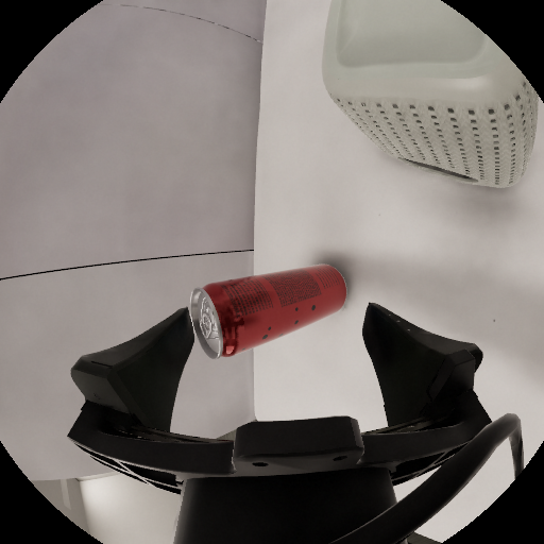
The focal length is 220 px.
| deeper object, the green basket located at (408, 69) vs the red soda can located at (236, 329) | the red soda can |
| the surface at (334, 429) compared to the surface at (291, 106), nearer | the surface at (334, 429) |
| the surface at (218, 97) or the surface at (226, 344) farther away | the surface at (218, 97) |
| measured depth of the surface at (395, 183) | 16.4 centimetres |
